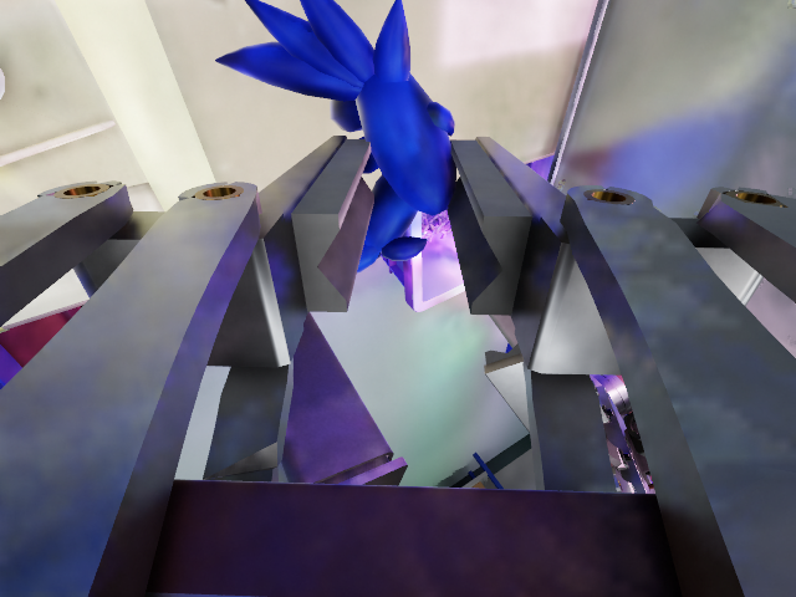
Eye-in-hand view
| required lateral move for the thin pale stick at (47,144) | Left. |
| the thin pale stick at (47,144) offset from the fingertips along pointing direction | 2.7 centimetres. |
